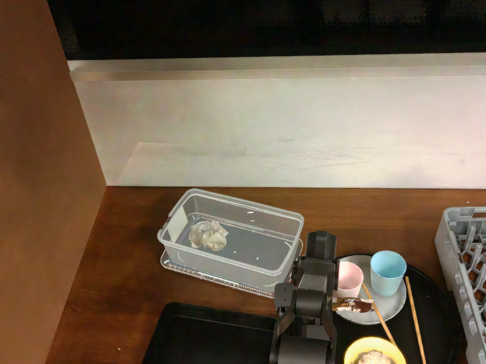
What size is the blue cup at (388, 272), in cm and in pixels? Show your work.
Physical size ≈ 10.2 cm
Opposite edges: (388, 251), (388, 296)
Size in the image = 296 − 251 = 45 px
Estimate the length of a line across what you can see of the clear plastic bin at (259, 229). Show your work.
Physical size ≈ 19.9 cm
Opposite edges: (217, 275), (240, 198)
Size in the image = √((240 − 217)² + (275 − 198)²) = 80 px
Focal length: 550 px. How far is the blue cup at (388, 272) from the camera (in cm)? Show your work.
Depth = focal length × physical size / size in the image = 550 × 10.2 / 45 = 124.7 cm
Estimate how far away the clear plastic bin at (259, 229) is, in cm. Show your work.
Depth = focal length × physical size / size in the image = 550 × 19.9 / 80 = 136.8 cm
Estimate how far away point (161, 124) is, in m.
1.402
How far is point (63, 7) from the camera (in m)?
1.245
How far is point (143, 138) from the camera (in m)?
1.439
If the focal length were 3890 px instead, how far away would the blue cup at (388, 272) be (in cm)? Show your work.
Depth = focal length × physical size / size in the image = 3890 × 10.2 / 45 = 881.7 cm
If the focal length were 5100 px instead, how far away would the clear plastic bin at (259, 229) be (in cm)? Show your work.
Depth = focal length × physical size / size in the image = 5100 × 19.9 / 80 = 1268.6 cm
